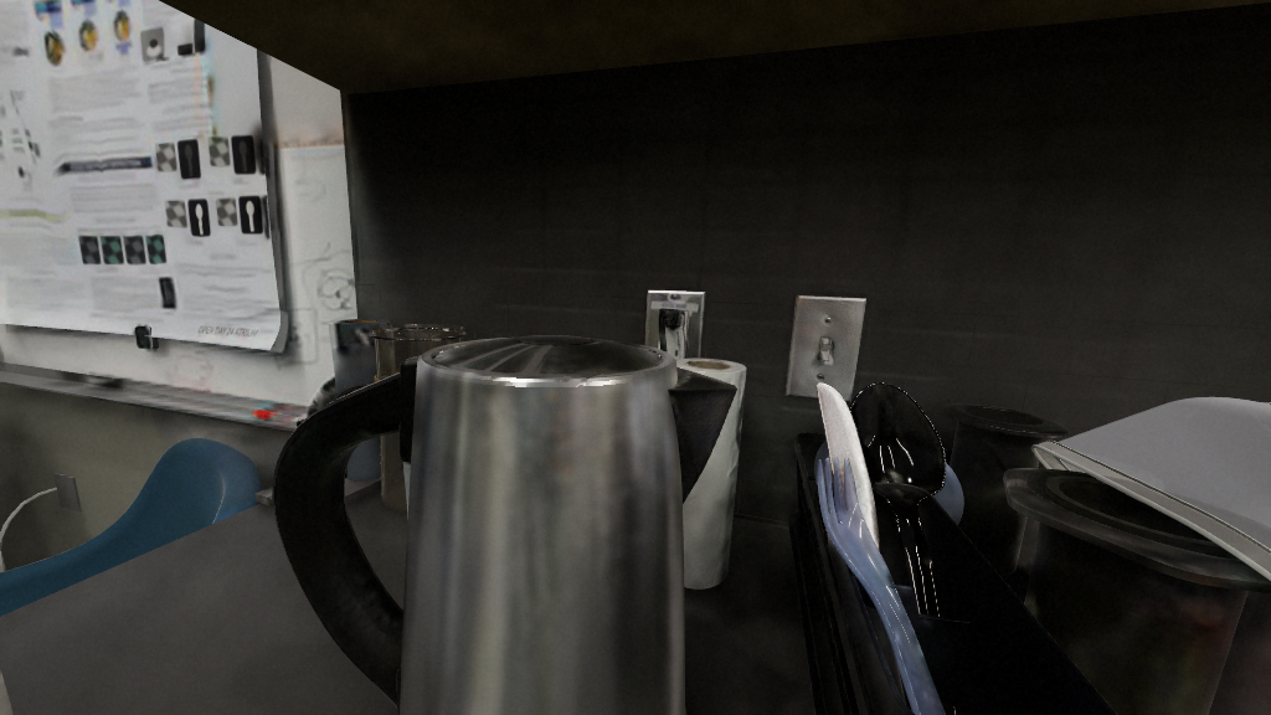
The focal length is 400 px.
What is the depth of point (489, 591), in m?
0.145
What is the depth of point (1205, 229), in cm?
34.1
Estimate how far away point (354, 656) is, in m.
0.213
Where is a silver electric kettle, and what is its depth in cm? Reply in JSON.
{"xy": [564, 598], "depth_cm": 14.7}
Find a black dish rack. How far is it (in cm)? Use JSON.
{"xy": [860, 689], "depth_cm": 15.2}
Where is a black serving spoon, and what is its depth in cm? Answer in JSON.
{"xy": [890, 413], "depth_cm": 26.1}
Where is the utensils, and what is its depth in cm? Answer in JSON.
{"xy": [857, 549], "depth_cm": 18.8}
